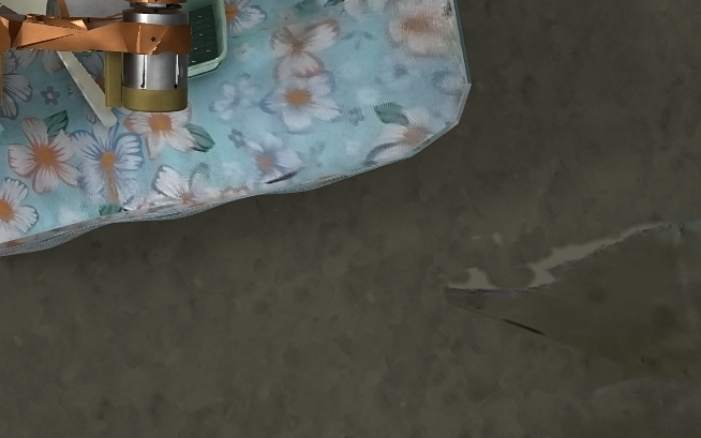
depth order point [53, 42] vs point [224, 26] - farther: point [224, 26]
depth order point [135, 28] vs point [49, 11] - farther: point [49, 11]
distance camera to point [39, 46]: 97.0 cm
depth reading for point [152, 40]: 96.4 cm
